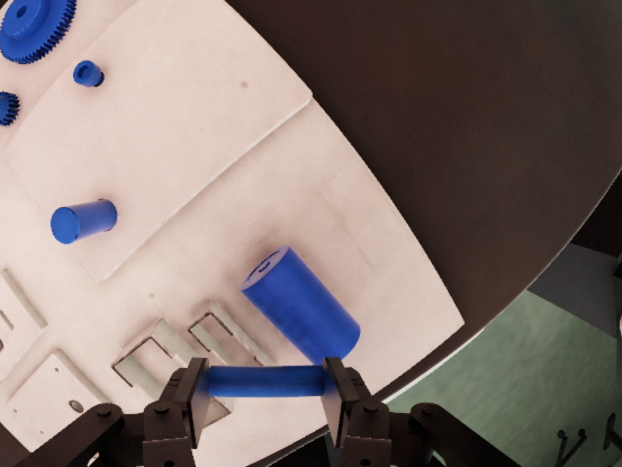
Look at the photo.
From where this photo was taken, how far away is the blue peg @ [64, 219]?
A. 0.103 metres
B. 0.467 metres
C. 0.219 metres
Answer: A. 0.103 metres
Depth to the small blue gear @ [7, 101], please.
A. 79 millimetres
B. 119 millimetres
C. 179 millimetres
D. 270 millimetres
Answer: B. 119 millimetres
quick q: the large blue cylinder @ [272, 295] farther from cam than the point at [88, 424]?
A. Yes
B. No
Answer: A. Yes
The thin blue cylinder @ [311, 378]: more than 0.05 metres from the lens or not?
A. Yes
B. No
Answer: A. Yes
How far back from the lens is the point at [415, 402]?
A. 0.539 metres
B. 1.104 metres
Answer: B. 1.104 metres
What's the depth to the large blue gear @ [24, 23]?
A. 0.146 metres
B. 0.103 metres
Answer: B. 0.103 metres
